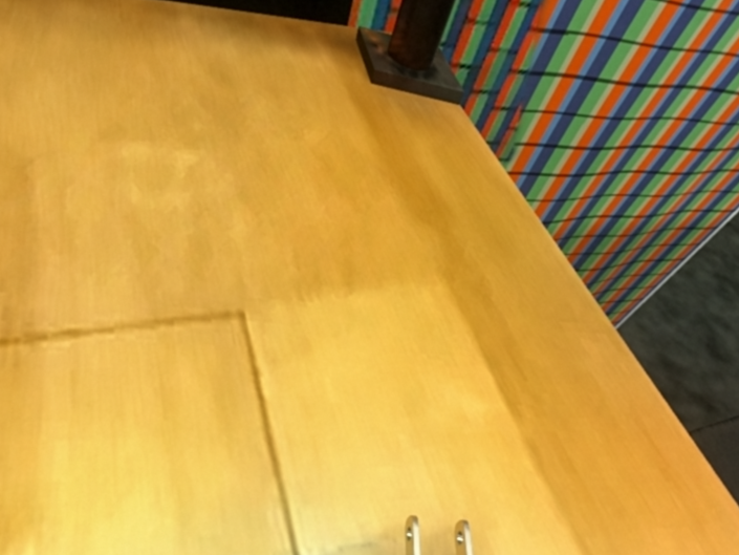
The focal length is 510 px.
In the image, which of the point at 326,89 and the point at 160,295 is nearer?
the point at 160,295

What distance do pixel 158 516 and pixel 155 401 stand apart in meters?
0.031

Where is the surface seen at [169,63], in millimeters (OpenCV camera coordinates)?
(-93, -98, 248)

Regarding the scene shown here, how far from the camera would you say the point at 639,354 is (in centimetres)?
131.5

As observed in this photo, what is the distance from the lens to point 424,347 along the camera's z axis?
17.0cm

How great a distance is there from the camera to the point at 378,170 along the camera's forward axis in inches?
9.16

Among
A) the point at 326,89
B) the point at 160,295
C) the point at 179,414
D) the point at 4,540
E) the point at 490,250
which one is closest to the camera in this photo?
the point at 4,540

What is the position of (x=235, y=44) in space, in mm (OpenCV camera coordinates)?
(-69, -119, 276)

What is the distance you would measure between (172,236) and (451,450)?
4.57 inches

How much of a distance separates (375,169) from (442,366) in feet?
0.343

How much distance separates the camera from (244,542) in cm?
11.6

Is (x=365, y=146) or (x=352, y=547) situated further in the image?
(x=365, y=146)

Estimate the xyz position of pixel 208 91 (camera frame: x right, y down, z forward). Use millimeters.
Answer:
(-73, -83, 240)

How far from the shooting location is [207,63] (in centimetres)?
25.6

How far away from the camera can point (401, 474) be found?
0.137m

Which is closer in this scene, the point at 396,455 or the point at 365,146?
the point at 396,455

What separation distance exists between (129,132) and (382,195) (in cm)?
10.3

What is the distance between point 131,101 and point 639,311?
4.953 ft

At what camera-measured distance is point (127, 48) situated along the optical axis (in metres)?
0.247

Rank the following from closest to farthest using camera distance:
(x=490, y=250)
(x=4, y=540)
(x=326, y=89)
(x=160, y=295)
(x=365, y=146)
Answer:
(x=4, y=540) < (x=160, y=295) < (x=490, y=250) < (x=365, y=146) < (x=326, y=89)

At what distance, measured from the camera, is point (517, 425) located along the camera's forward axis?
15.7cm

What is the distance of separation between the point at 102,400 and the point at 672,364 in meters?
1.492

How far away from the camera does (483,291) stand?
196 mm
